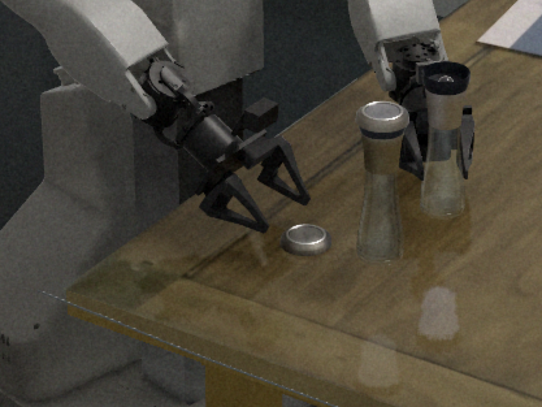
| viewer distance to the glass container located at (384, 187) | 2.90 metres |
| distance from camera to the surface at (203, 1) | 3.32 metres |
| the surface at (126, 87) to the glass container located at (384, 187) dist | 0.35 metres |
| measured depth of the surface at (425, 146) | 3.10 metres |
| how much farther the surface at (85, 342) is than the surface at (126, 87) | 0.66 metres |
| the surface at (4, 330) camera distance | 3.62 metres |
| est. distance the surface at (203, 1) to the surface at (425, 146) | 0.42 metres |
| measured depth of the surface at (296, 401) | 3.64 metres |
